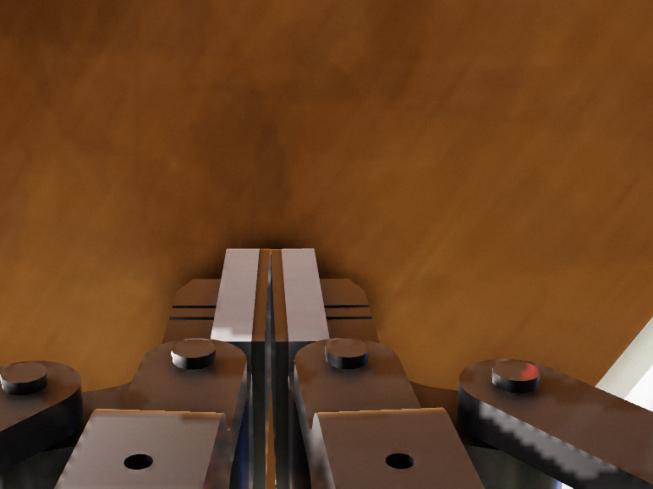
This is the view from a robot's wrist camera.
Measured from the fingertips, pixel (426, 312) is 2.6 centimeters away.
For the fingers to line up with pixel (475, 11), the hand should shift 3.0 centimeters to the right.
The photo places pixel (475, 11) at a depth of 15.1 centimeters.
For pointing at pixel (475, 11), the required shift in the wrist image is up.
